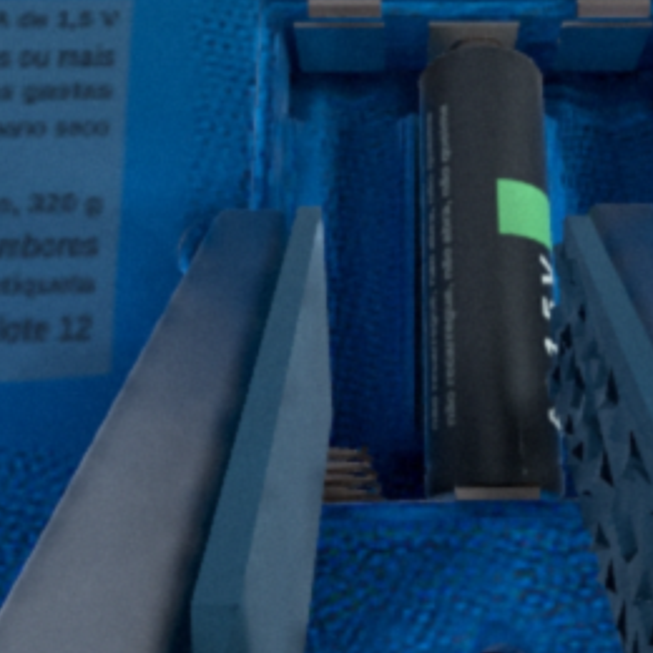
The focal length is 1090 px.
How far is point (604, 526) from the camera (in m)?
0.07
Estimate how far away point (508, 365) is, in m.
0.11
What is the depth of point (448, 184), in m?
0.12
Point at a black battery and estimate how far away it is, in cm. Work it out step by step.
Location: (483, 237)
Edges: (422, 274), (552, 271)
Size in pixels = √((552 − 422)² + (274 − 271)²) = 130 px
Actual size ≈ 1.4 cm
Distance from the camera = focal length × actual size ÷ size in pixels = 1090 × 1.4 ÷ 130 = 11.7 cm
